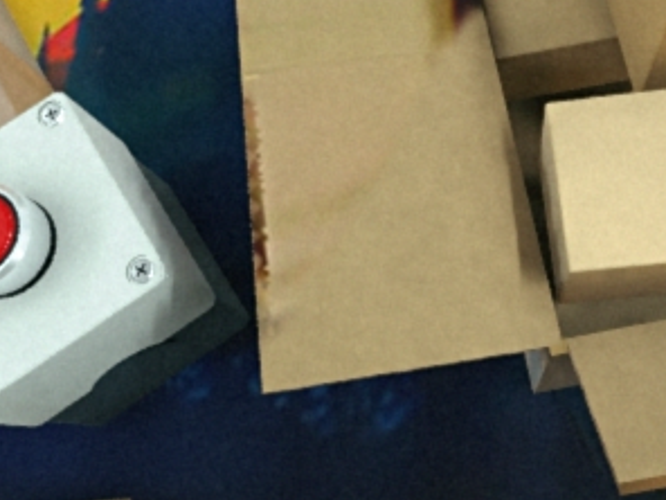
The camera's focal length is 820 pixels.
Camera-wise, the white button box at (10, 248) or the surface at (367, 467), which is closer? the white button box at (10, 248)
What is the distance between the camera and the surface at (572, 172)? 0.172 m
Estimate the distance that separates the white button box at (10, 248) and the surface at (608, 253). 0.156 m
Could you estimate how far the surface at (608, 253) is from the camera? 0.166 m
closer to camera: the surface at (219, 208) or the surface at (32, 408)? the surface at (32, 408)
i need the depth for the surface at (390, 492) 0.288 m
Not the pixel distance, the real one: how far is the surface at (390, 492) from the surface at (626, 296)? 0.127 m
